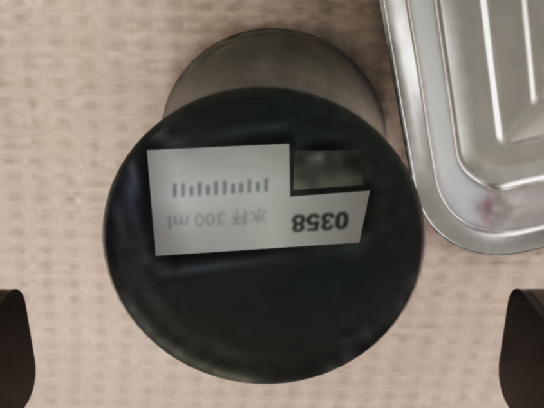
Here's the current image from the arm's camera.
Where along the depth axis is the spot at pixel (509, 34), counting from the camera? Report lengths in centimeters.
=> 21.6 centimeters
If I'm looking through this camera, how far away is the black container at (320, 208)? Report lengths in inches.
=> 5.6 inches
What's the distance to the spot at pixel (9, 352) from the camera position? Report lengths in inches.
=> 3.9 inches
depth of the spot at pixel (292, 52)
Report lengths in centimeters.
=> 19.3 centimeters
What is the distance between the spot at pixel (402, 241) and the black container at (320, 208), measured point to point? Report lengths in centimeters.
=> 2.2 centimeters
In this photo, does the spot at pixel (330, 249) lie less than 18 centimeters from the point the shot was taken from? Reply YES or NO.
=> YES
